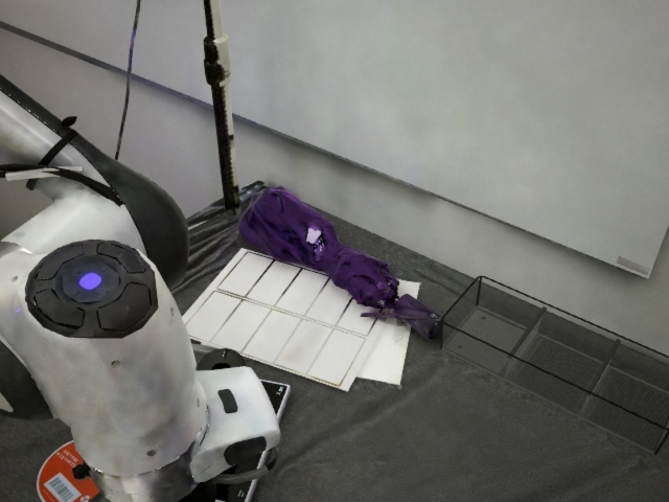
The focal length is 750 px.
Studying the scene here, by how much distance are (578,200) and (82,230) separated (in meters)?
0.733

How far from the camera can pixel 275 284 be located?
118.2cm

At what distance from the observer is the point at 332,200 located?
52.12 inches

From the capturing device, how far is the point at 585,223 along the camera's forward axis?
103.6cm

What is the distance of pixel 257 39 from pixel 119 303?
912 mm

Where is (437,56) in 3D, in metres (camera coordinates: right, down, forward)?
(0.145, -0.273, 1.048)

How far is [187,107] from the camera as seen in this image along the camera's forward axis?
1.436m

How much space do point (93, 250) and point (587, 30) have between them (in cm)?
70.4

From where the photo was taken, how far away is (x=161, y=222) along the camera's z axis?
522 millimetres

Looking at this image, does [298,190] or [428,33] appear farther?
[298,190]

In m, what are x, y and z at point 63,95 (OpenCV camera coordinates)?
(-0.601, -0.344, 1.673)

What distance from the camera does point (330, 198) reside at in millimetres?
1324

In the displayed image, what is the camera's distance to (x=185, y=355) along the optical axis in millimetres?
450

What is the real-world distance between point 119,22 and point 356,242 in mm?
627

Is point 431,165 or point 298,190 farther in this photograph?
point 298,190

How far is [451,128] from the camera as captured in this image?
1.094 meters

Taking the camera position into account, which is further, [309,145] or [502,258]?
[309,145]
